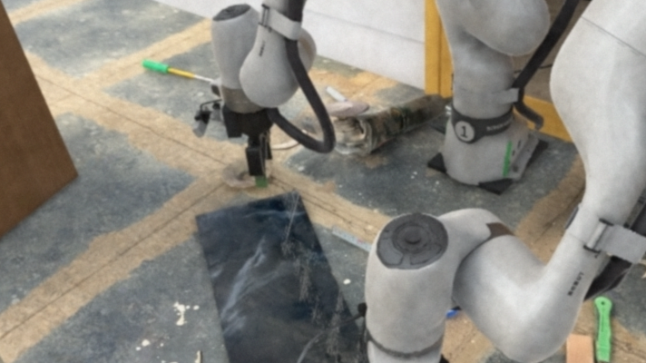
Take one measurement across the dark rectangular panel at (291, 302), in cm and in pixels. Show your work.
True span: about 19.9 cm
Edges: (219, 319), (341, 291)
Span in pixels = sqrt((341 - 219)^2 + (319 - 291)^2) = 125 px
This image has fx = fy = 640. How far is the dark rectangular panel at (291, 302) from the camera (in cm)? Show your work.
Distance = focal length * true span / span in pixels = 640 * 19.9 / 125 = 101.9 cm
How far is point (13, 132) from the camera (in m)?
1.179
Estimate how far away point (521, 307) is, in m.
0.600
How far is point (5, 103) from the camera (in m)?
1.153
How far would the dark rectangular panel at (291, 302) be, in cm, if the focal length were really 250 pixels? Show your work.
Distance = focal length * true span / span in pixels = 250 * 19.9 / 125 = 39.8 cm
